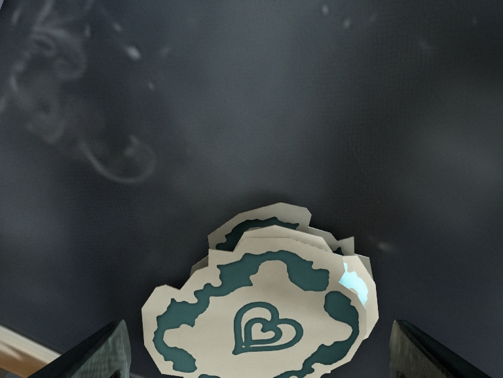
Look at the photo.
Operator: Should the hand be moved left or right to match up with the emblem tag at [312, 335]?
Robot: Right
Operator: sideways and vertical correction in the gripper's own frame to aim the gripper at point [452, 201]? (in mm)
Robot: Right by 54 millimeters; up by 35 millimeters
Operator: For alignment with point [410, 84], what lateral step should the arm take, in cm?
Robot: Right by 3.7 centimeters
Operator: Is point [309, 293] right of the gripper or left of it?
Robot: Right
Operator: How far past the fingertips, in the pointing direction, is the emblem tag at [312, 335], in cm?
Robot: 0.7 centimeters
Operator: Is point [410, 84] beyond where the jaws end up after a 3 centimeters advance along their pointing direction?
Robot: No
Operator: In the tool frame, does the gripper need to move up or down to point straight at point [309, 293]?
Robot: Up
